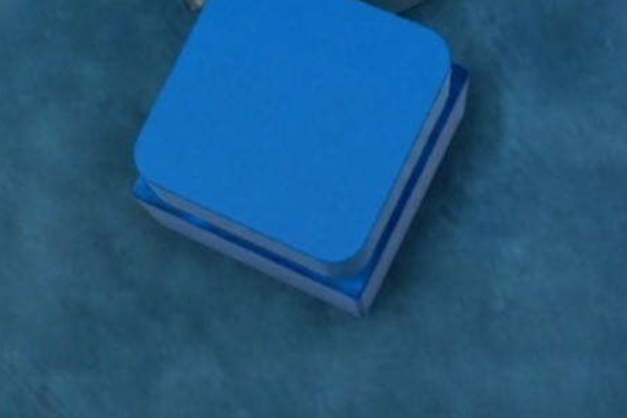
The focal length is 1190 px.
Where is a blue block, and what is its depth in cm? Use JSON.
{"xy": [287, 69], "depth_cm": 27.2}
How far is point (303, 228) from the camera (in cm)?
26.6
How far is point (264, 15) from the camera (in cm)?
27.5
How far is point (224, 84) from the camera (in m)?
0.27
